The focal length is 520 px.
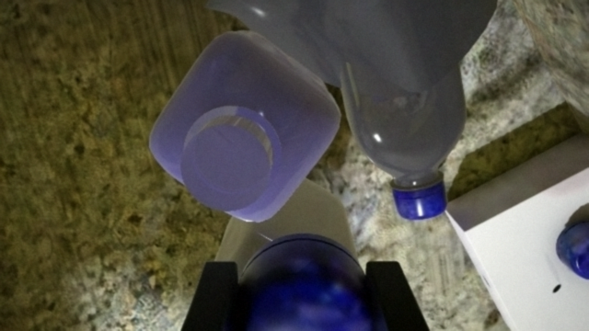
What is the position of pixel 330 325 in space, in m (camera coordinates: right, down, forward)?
(0.007, 0.032, 0.103)

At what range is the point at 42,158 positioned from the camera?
33.2 centimetres

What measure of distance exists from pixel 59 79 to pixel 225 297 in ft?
0.89

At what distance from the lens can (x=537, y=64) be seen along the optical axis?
0.32m

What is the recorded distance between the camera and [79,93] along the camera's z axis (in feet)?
1.05

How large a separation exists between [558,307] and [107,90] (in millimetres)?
304

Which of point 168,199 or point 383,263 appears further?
point 168,199

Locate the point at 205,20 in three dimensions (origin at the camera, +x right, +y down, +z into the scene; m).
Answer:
(-0.053, -0.087, 0.311)

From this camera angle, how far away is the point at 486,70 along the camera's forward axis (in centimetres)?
31.8

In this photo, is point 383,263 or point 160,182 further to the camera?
point 160,182

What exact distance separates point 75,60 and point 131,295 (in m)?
0.16

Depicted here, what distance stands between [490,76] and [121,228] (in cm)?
25.7

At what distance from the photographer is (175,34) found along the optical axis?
1.026 ft

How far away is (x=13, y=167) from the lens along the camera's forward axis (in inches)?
13.13

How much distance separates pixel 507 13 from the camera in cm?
31.0

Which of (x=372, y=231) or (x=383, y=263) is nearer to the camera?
(x=383, y=263)

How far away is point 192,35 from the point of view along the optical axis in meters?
0.31
